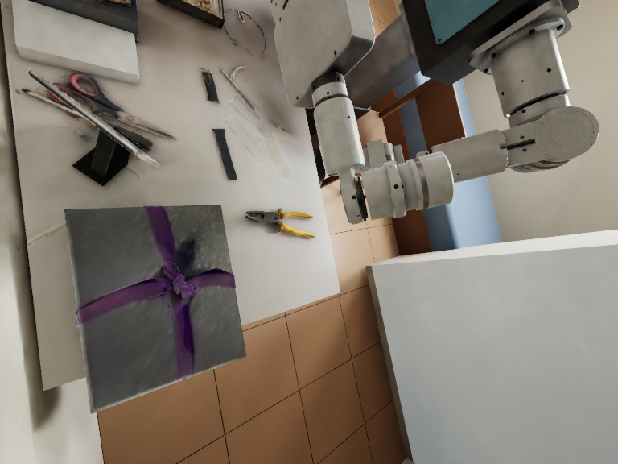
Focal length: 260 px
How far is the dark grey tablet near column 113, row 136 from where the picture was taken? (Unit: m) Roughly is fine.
~0.33 metres.

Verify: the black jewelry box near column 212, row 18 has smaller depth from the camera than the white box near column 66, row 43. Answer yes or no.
No.

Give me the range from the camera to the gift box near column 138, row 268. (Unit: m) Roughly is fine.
~0.43 metres.

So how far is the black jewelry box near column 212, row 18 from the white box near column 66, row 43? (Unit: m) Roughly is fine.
~0.34 metres.

